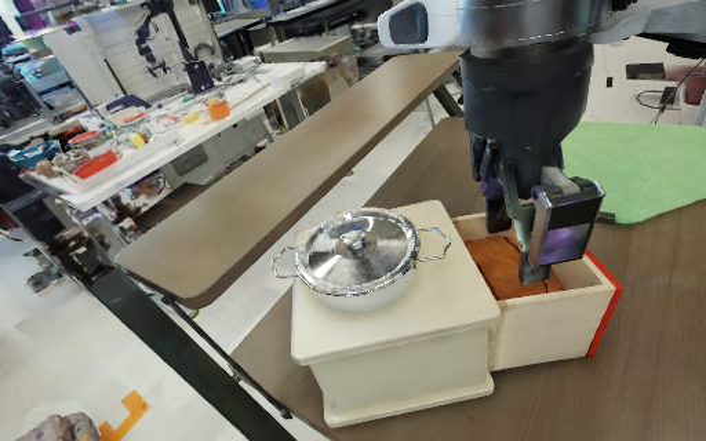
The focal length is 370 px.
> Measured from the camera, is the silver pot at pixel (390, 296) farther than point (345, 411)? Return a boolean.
false
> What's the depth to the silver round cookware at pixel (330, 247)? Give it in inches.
11.7 inches
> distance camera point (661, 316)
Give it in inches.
13.4 inches
